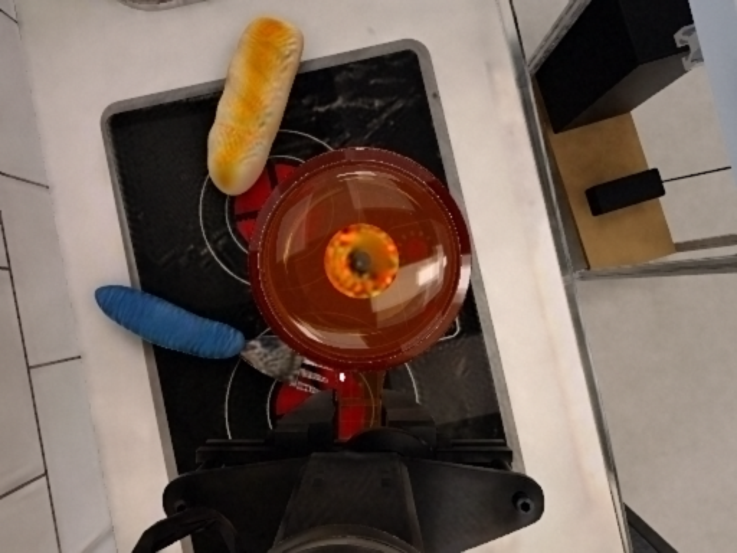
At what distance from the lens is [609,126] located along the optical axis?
837 mm

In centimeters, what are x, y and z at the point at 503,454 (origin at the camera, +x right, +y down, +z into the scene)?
(4.2, 5.6, 12.3)

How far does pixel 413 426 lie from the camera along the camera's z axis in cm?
12.2

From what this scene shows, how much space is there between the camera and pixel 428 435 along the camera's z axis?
0.122 metres

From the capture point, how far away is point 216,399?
0.220 m

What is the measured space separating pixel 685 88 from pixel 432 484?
1.197 metres

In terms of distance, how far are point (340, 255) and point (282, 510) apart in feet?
0.246

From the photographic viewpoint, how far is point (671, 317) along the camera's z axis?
0.903 meters

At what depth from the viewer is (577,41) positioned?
68.1cm

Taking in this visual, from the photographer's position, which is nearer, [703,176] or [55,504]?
[55,504]

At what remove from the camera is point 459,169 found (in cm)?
22.8

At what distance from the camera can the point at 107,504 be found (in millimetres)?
221

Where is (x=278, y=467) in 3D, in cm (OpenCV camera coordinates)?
(-2.4, 5.1, 10.5)

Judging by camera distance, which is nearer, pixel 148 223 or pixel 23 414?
pixel 23 414

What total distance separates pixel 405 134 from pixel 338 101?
0.139ft

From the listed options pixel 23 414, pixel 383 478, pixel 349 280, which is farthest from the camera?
pixel 23 414

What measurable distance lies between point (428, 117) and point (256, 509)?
20.4 cm
